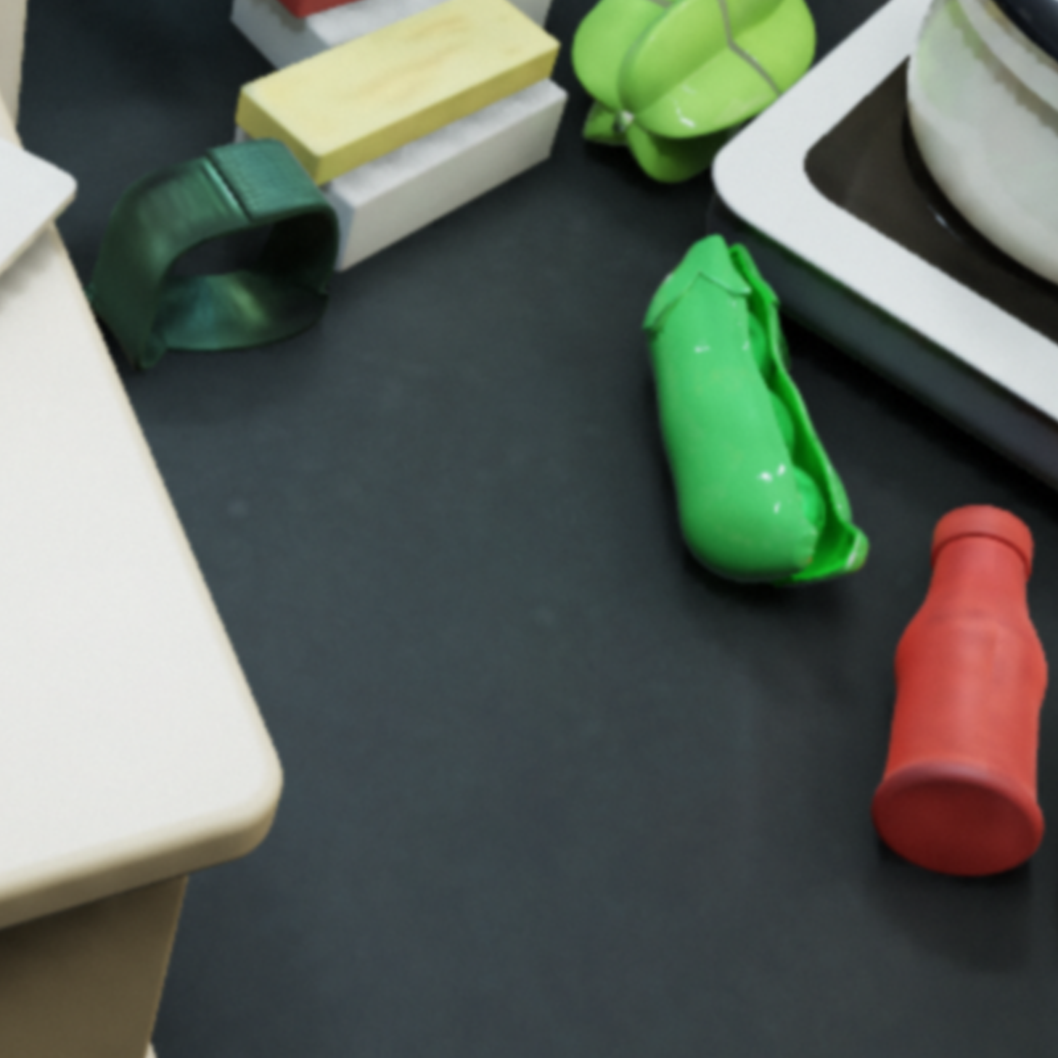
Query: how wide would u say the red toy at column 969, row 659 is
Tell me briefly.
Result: The real width of the red toy at column 969, row 659 is roughly 2.9 cm.
